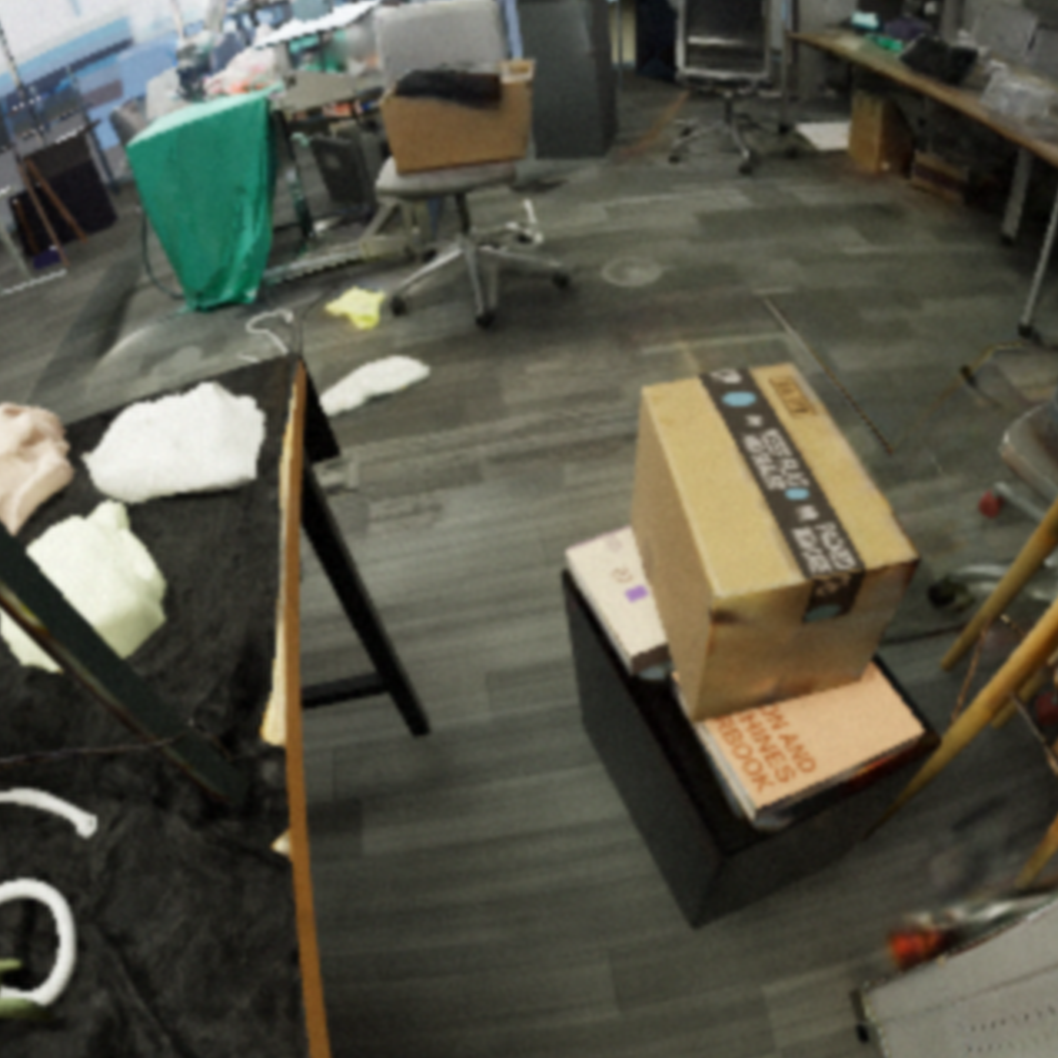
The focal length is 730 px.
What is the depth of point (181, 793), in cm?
49.4
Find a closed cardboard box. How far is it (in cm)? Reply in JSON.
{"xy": [823, 560], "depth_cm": 66.4}
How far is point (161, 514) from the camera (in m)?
0.711
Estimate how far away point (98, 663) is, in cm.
34.3
